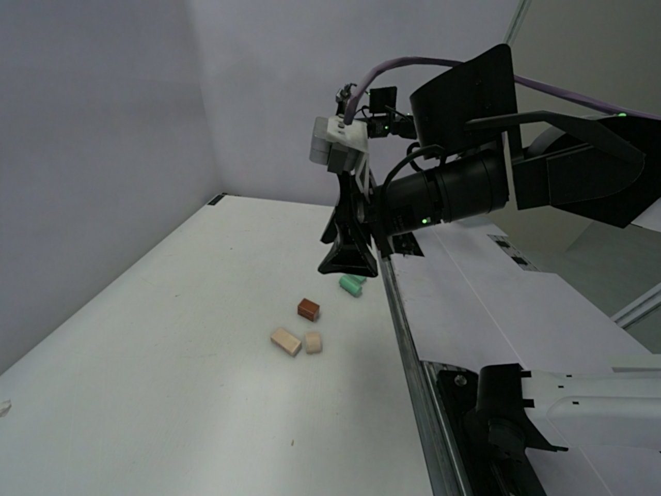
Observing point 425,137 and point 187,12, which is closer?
point 425,137

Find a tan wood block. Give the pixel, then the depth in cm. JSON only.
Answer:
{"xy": [277, 338], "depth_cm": 45.3}

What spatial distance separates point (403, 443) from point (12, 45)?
35.71 inches

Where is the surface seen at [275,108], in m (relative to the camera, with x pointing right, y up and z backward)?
(-0.222, 0.565, -0.870)

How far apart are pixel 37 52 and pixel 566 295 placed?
54.56 inches

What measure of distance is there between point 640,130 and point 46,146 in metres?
0.77

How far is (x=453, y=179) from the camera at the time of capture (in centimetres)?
18.7

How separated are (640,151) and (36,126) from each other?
767mm

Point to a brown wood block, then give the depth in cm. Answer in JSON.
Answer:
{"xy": [304, 310], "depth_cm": 50.2}

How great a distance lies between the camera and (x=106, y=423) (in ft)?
1.09

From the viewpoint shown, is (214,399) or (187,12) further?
(187,12)

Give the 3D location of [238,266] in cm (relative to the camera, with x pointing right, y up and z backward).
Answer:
(-27.2, -5.4, -63.8)

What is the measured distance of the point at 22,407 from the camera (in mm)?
337

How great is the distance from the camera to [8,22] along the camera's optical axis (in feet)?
1.13

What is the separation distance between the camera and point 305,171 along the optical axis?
1004 millimetres

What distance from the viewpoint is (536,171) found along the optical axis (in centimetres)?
14.7

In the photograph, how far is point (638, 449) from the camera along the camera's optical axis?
372 mm

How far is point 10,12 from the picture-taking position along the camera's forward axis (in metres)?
0.34

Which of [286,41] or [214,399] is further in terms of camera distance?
[286,41]
